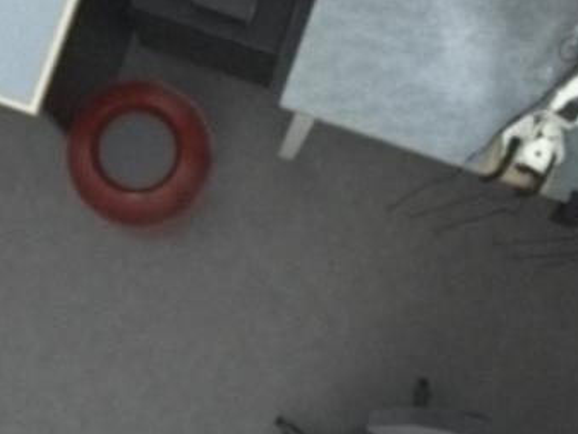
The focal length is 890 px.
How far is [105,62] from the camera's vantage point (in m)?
2.191

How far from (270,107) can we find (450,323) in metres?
0.748

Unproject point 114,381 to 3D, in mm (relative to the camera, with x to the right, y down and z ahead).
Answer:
(-468, 442, 2343)

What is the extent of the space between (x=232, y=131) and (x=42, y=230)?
584 mm

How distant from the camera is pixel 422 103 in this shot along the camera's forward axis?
1715mm

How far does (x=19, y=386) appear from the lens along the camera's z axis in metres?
2.319

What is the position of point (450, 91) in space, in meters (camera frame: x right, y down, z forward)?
(0.293, -0.231, 1.722)

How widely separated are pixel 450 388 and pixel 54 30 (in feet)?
4.599

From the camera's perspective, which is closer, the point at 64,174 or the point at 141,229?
the point at 141,229

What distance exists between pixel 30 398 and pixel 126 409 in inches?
10.29

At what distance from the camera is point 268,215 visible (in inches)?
95.31

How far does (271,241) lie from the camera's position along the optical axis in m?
2.415

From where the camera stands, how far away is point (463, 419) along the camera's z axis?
1324 millimetres

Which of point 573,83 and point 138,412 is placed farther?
point 138,412

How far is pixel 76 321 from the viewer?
2.349m

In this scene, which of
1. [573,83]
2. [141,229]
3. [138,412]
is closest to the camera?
[573,83]

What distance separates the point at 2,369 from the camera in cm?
231.9
